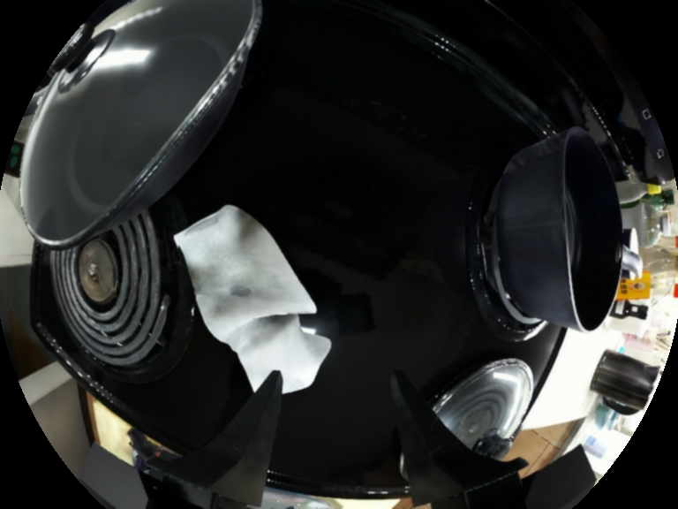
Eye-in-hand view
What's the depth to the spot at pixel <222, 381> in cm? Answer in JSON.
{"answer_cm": 17.2}
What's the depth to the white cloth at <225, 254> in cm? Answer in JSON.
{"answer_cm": 15.9}
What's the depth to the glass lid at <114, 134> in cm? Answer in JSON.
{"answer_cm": 7.3}
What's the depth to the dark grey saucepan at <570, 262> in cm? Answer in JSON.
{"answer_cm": 21.1}
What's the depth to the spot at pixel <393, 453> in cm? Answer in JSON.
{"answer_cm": 19.7}
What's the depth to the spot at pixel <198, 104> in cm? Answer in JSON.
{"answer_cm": 8.8}
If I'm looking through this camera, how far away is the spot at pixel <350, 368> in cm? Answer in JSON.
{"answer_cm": 18.8}
